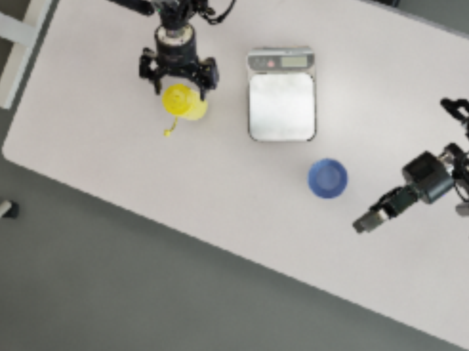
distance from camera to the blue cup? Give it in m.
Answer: 1.66 m.
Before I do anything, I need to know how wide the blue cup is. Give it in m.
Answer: 0.08 m.
